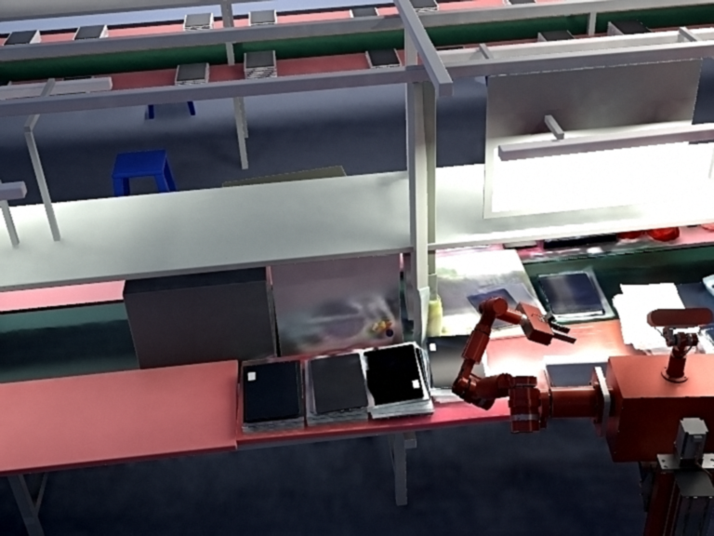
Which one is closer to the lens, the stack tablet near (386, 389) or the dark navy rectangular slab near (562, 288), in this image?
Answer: the stack tablet
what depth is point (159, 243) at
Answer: 3.06 m
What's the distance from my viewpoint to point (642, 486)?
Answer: 2.28 m
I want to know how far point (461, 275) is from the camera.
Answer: 3.55 m
